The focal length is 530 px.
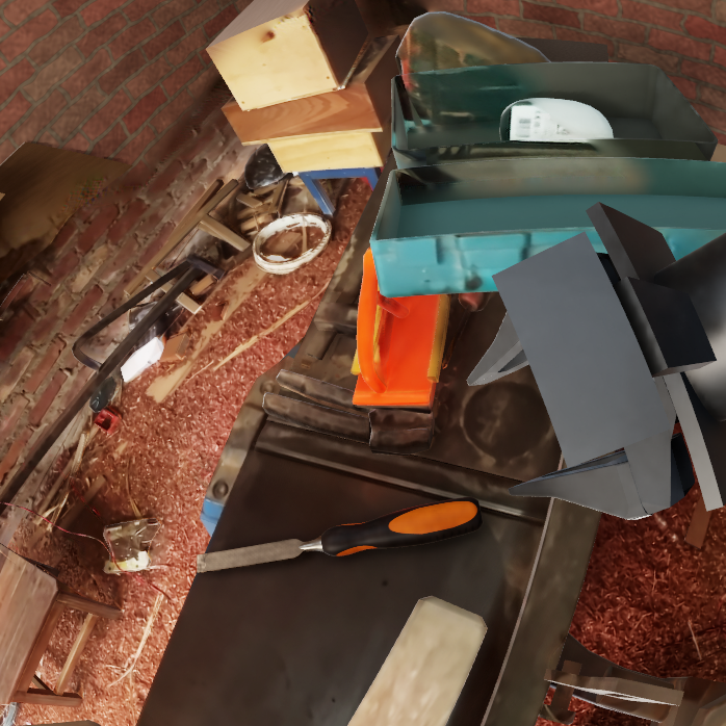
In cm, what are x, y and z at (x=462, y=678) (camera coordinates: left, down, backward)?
(-3.4, 9.9, -14.5)

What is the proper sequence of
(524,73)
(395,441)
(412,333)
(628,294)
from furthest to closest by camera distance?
(524,73) → (412,333) → (395,441) → (628,294)

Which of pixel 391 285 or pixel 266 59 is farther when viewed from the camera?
pixel 266 59

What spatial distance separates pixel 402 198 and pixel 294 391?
0.24 meters

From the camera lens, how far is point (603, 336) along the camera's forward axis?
9.5 cm

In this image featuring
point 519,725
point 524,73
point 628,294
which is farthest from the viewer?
point 524,73

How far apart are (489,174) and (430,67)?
1.142 feet

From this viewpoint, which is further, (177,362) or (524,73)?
(177,362)

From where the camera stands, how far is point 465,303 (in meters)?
0.54

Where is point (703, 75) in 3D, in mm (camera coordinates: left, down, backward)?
(-1210, -1059, -1424)

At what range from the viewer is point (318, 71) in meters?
1.22

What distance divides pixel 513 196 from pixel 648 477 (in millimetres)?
445

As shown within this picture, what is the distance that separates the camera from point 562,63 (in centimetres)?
64.3

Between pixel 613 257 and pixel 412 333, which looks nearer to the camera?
pixel 613 257

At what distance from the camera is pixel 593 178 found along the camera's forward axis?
506 millimetres

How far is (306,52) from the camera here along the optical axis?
46.43 inches

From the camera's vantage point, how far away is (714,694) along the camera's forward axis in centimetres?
22.9

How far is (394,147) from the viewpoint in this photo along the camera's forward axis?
0.58m

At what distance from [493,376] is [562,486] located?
0.06m

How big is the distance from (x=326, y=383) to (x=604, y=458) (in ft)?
1.16

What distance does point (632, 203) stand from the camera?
19.02 inches

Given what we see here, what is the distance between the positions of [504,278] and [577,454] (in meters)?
0.04

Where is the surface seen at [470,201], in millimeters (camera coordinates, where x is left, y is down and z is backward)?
(-115, -173, -538)
